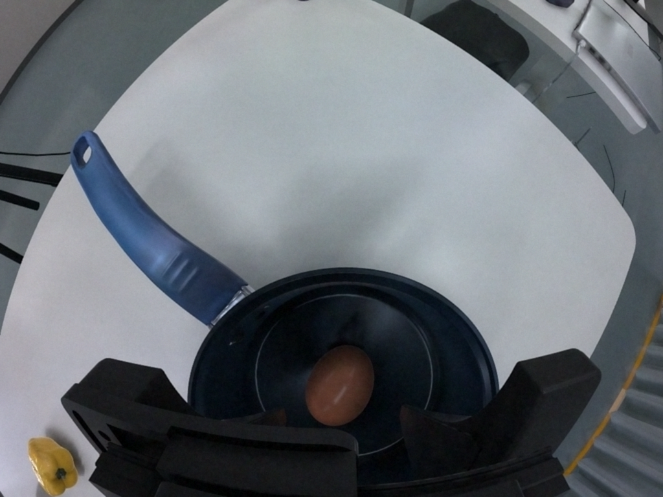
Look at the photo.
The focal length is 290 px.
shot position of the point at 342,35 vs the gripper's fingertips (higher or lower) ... higher
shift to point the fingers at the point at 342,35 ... right by 0.0 cm, then up by 26.9 cm
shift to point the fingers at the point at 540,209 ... right by 18.6 cm, then up by 9.8 cm
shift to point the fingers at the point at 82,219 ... left by 28.7 cm, then up by 8.9 cm
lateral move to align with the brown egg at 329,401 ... left by 0.8 cm
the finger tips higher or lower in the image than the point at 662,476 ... higher
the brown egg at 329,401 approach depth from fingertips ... 1.8 cm
